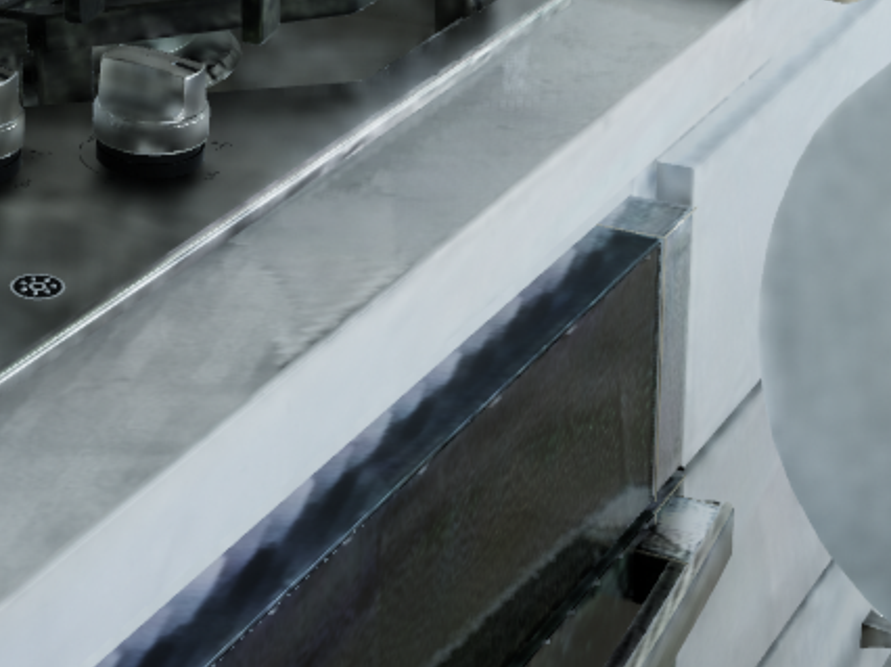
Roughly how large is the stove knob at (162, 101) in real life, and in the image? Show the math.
Actual size ≈ 4.0 cm
Edge pixels: (98, 96), (208, 106)
Size in pixels = √((208 - 98)² + (106 - 96)²) = 110 px
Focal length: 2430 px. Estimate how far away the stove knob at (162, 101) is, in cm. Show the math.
Distance from the camera = focal length · actual size / size in pixels = 2430 · 4.0 / 110 = 88.4 cm
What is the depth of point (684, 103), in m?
1.032
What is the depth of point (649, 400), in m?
1.078
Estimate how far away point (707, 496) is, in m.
1.212
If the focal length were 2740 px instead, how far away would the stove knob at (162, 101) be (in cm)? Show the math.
Distance from the camera = focal length · actual size / size in pixels = 2740 · 4.0 / 110 = 99.6 cm
